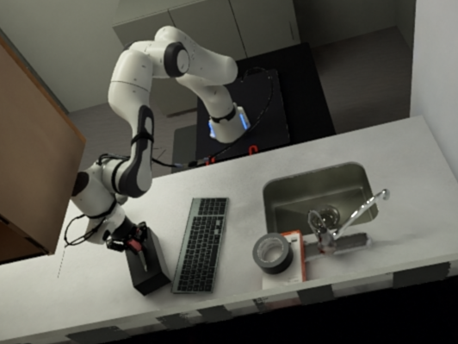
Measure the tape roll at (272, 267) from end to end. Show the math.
True span ~ 12.5 cm
Opposite edges: (259, 238), (288, 268)
Span in pixels = sqrt((288 - 259)**2 + (268 - 238)**2) = 42 px
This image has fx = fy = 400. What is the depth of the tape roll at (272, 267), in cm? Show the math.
Depth = focal length * true span / span in pixels = 400 * 12.5 / 42 = 119.0 cm
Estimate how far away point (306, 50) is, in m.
2.114
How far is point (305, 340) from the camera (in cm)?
193.6
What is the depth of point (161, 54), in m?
1.188
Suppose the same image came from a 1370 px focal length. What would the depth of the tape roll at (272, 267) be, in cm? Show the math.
Depth = focal length * true span / span in pixels = 1370 * 12.5 / 42 = 407.7 cm
